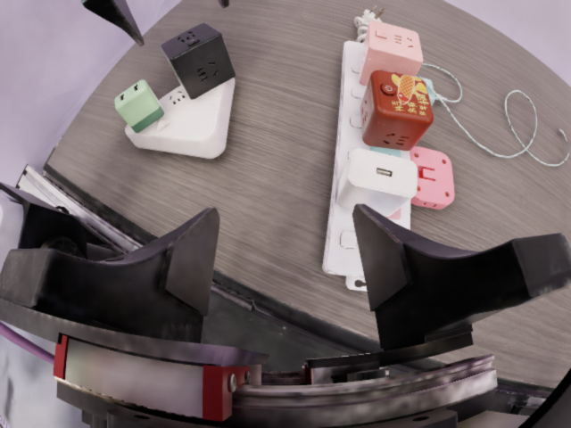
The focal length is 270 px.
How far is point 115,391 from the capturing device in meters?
0.027

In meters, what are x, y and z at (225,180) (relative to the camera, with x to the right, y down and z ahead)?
(-0.065, -0.036, 0.280)

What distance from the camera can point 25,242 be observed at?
0.102 m

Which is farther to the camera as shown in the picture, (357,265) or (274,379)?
(357,265)

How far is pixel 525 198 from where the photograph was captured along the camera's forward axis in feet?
0.872

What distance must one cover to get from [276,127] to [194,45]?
131 millimetres

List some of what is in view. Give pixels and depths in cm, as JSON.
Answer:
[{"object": "green plug", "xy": [148, 110], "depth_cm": 24.3}, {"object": "dark red cube adapter", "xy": [404, 107], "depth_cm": 19.9}, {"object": "black cube plug adapter", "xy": [199, 44], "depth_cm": 21.6}, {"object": "white power strip", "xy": [211, 111], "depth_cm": 25.2}, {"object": "white usb charger", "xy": [387, 175], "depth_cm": 18.9}]

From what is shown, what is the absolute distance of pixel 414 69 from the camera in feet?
0.746

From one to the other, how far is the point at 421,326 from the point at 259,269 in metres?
0.195

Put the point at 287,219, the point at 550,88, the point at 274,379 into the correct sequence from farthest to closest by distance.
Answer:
the point at 550,88 → the point at 287,219 → the point at 274,379

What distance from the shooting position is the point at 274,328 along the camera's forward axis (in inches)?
9.33

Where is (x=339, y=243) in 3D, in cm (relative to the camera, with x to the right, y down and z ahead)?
(4.7, 2.6, 22.8)

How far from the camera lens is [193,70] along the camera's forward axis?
23.6 cm

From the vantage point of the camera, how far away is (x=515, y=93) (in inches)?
12.54

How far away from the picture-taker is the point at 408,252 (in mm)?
85

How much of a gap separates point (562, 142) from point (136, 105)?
2.244 ft

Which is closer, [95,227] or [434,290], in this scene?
[434,290]

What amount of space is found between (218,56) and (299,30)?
188 millimetres
